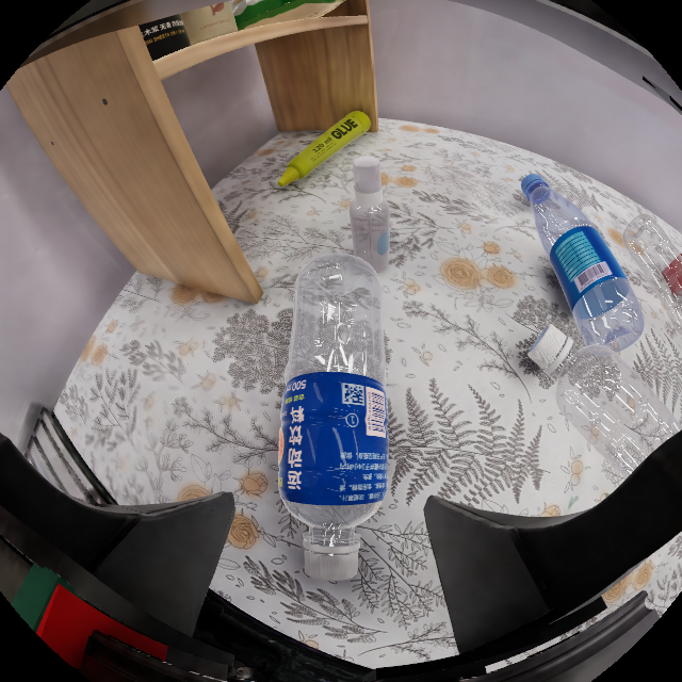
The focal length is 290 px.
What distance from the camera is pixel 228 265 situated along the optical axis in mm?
214

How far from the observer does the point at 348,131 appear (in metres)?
0.361

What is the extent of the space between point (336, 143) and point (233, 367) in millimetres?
339

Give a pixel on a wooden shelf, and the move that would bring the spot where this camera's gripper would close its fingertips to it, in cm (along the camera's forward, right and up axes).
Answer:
(122, 163), offset (1.6, -14.6, 18.9)

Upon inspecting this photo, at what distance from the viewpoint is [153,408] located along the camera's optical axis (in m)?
0.222

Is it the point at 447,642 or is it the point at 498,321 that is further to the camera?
the point at 498,321

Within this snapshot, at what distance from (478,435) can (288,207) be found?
315 millimetres

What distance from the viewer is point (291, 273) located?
0.272 meters

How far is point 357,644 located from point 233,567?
0.105 m

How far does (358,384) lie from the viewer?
0.151 meters

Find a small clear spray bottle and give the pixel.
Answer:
[371, 247]

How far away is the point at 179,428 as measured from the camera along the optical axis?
0.211 meters

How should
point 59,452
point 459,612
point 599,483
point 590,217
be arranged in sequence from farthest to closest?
point 590,217 → point 59,452 → point 599,483 → point 459,612

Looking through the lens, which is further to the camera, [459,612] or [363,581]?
[363,581]

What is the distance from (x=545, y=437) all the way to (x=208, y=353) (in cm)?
28.8

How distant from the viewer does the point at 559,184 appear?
0.315 m

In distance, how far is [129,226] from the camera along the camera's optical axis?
0.689 feet

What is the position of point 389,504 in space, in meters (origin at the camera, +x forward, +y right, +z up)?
(0.171, 0.032, -0.109)

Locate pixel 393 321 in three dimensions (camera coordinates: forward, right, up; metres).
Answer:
(0.235, 0.043, 0.016)
